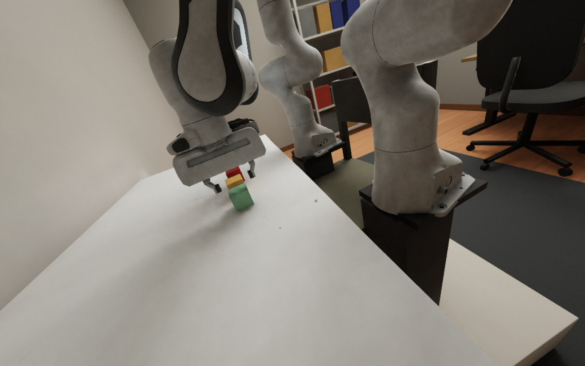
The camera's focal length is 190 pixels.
The z-distance from the camera to the point at (52, 350) is 29.0cm.
The difference in camera distance, the green block at (239, 196) minus the point at (393, 92), is 13.5cm.
Seen from the camera, the point at (79, 15) lies at a depth of 113.7cm.
